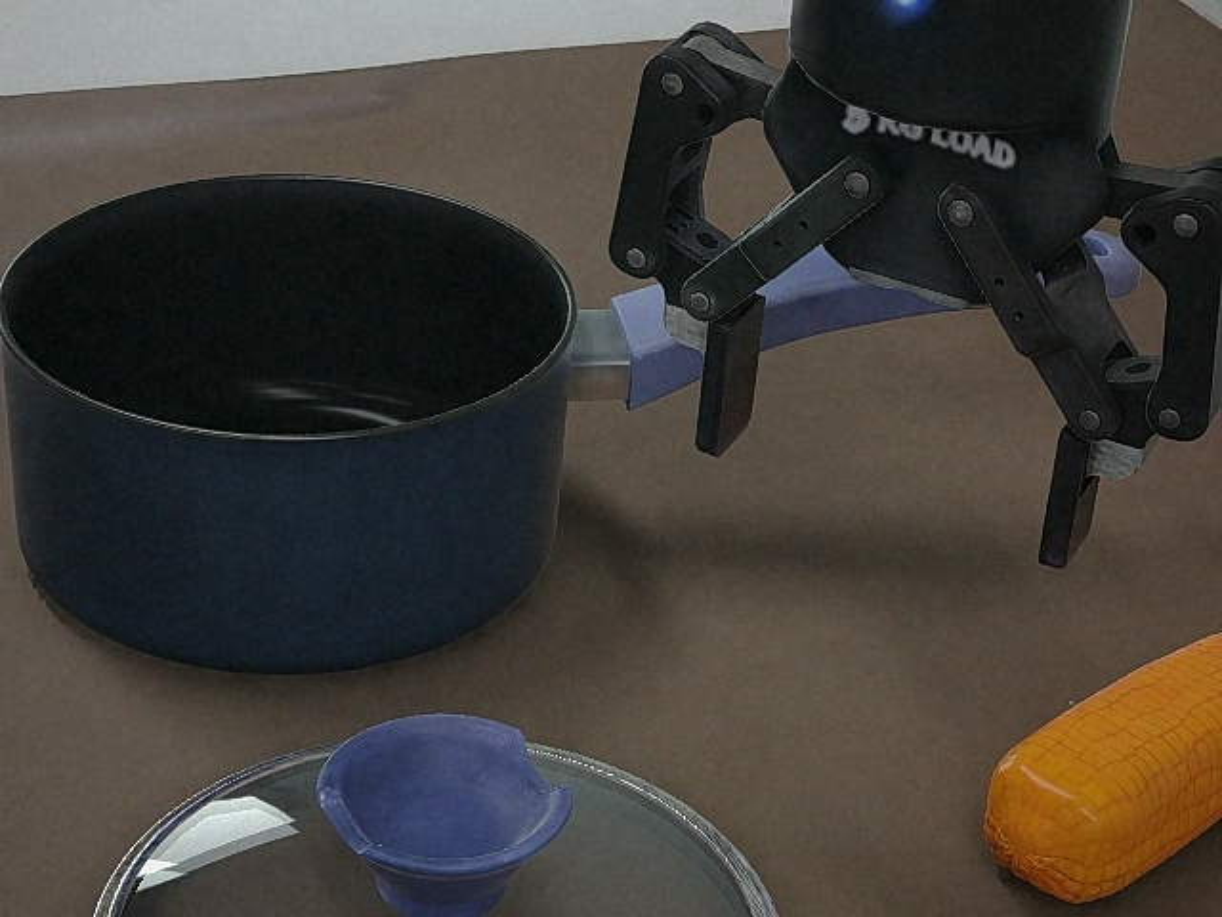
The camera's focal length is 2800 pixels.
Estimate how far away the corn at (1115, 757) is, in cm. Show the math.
Physical span ≈ 4.6 cm
Edge pixels: (1080, 703), (1175, 850)
Span in the image = √((1175 - 1080)² + (850 - 703)²) = 175 px
Distance from the camera = focal length × physical span / span in the image = 2800 × 4.6 / 175 = 73.6 cm
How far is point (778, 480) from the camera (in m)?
0.92
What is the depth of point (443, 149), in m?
1.12
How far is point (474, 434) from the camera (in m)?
0.78
